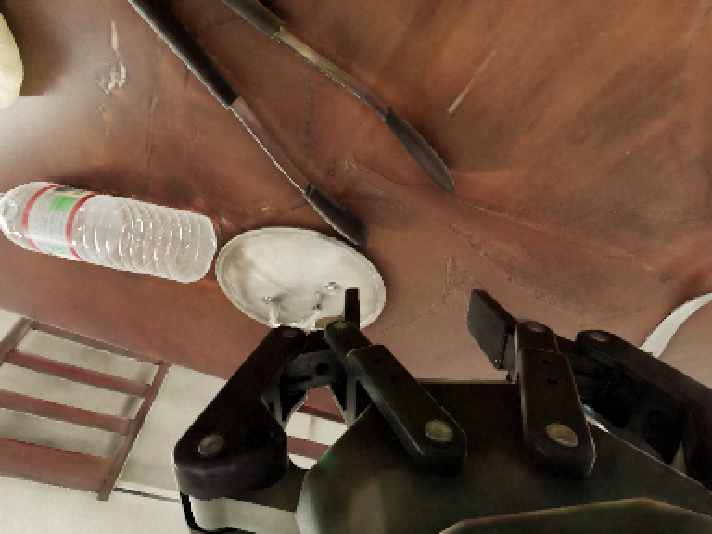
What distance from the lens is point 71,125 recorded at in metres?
0.248

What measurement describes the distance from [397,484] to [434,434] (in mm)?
12

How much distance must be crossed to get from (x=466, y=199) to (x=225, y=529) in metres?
0.255

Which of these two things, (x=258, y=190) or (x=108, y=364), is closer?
(x=258, y=190)

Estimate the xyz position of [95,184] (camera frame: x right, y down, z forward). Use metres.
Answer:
(-0.243, -0.076, 0.290)

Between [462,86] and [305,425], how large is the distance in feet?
4.167

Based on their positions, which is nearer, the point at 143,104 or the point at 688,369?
the point at 143,104

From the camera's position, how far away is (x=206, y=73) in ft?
0.646

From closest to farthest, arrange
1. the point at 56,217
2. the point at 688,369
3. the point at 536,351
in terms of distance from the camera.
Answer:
the point at 536,351 < the point at 56,217 < the point at 688,369

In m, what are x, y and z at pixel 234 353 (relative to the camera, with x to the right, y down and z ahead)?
(-0.201, 0.141, 0.521)

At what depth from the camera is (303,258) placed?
32.4 cm

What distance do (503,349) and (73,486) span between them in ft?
3.714

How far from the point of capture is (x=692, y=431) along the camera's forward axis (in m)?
0.081

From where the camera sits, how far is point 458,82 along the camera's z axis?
0.672 ft

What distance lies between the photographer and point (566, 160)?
236 millimetres

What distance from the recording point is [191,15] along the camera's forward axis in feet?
0.622

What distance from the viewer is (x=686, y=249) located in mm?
284
